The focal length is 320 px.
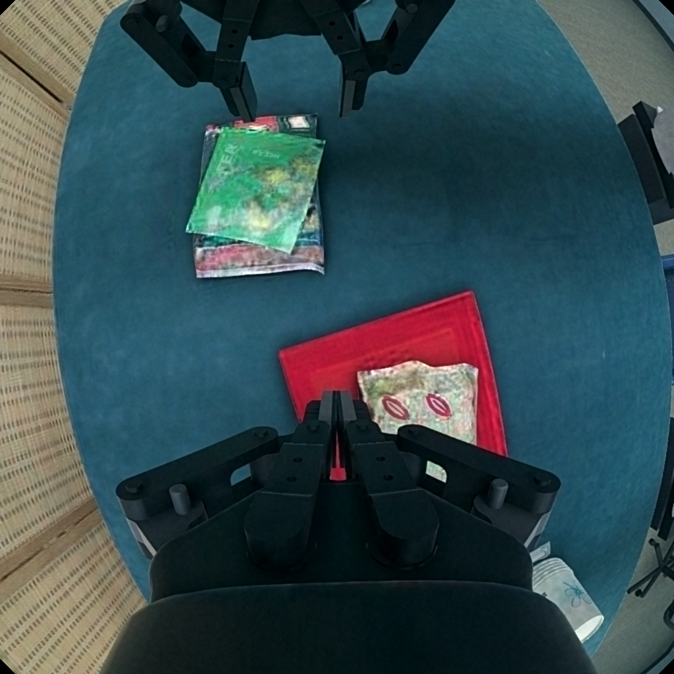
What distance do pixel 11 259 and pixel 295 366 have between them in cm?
65.1

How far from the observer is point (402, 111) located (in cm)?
24.0

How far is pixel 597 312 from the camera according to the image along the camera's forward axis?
0.24 meters

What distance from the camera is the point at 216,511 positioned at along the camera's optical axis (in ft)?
0.28

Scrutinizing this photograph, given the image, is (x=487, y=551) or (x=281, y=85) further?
(x=281, y=85)

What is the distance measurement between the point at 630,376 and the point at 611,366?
1.63 inches

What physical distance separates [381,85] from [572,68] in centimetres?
30.5

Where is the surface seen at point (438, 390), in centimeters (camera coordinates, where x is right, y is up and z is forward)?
(7.1, -3.8, 21.5)

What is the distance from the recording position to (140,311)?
24.0 centimetres

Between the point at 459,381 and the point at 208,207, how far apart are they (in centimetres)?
22.8

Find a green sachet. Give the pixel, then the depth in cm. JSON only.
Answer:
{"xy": [259, 197], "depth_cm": 21.9}

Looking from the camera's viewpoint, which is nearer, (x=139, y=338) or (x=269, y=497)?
(x=269, y=497)

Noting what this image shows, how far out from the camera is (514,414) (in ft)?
0.80

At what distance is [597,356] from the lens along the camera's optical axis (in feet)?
0.81

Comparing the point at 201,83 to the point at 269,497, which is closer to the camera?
the point at 269,497

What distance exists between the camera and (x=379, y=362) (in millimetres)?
232

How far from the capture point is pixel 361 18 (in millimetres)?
237

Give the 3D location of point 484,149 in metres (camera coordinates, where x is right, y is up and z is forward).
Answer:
(0.137, 0.174, 0.241)
